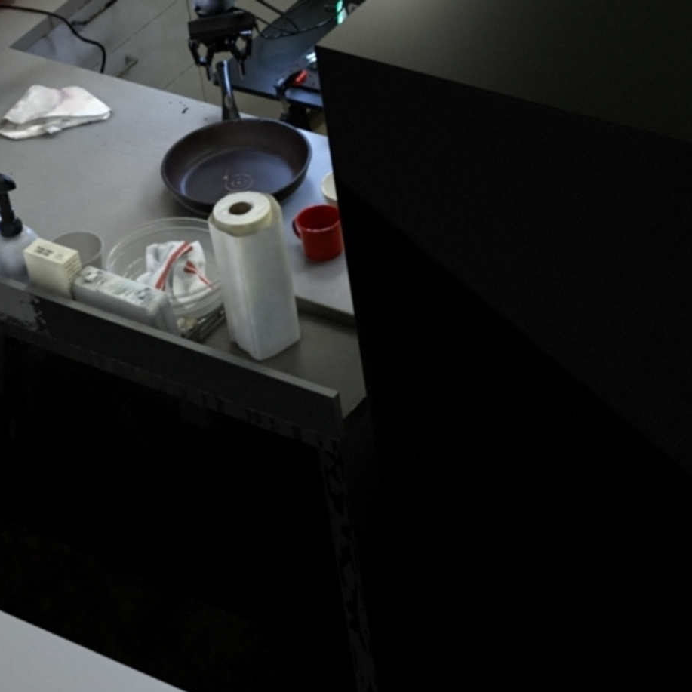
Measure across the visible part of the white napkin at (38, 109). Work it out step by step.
Physical span ~ 20.8 cm
Endpoints: (3, 116), (97, 98)
Span in the image = sqrt((97 - 3)**2 + (116 - 98)**2) = 96 px
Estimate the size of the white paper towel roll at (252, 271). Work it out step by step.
Physical span ~ 31.5 cm
Endpoints: (240, 192), (266, 358)
Span in the image = sqrt((266 - 240)**2 + (358 - 192)**2) = 168 px
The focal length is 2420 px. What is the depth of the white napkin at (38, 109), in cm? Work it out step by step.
Depth = focal length * physical span / span in the image = 2420 * 20.8 / 96 = 524.3 cm
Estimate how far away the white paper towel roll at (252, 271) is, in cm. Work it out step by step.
Depth = focal length * physical span / span in the image = 2420 * 31.5 / 168 = 453.8 cm
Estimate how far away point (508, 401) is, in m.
3.99
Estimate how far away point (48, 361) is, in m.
5.00
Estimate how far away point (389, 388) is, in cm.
415.8
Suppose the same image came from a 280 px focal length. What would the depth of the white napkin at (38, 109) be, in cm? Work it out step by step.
Depth = focal length * physical span / span in the image = 280 * 20.8 / 96 = 60.7 cm
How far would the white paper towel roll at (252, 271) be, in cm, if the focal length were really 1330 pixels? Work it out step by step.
Depth = focal length * physical span / span in the image = 1330 * 31.5 / 168 = 249.4 cm
